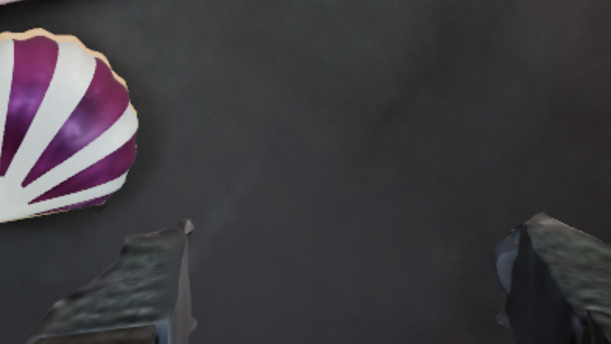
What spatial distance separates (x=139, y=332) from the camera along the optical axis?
11.1 centimetres

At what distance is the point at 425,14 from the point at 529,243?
260 millimetres

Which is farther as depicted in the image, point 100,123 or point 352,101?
point 352,101

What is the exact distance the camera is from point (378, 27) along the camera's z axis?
379 millimetres

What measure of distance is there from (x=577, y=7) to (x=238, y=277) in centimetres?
14.5

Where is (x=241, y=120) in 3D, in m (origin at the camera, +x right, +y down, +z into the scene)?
(-0.020, -0.016, 0.368)

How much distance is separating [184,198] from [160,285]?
0.248 meters

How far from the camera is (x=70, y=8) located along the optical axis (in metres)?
0.347

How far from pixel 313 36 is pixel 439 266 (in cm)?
8.9

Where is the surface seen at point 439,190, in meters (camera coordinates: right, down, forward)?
(0.044, 0.006, 0.393)

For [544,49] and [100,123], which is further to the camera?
[544,49]

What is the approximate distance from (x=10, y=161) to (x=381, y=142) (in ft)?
0.391

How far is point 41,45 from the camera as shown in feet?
1.071

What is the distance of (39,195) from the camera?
339 mm

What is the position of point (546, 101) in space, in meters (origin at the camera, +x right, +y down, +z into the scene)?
(0.081, -0.024, 0.402)

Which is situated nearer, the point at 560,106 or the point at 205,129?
the point at 205,129

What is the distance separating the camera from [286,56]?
370 mm

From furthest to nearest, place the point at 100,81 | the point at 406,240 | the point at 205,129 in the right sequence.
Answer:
the point at 406,240, the point at 205,129, the point at 100,81

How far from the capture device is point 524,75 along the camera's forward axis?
39.8cm

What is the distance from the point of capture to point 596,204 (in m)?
0.414

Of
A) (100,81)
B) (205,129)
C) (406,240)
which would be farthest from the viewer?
(406,240)

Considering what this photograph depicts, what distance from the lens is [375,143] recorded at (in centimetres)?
38.4
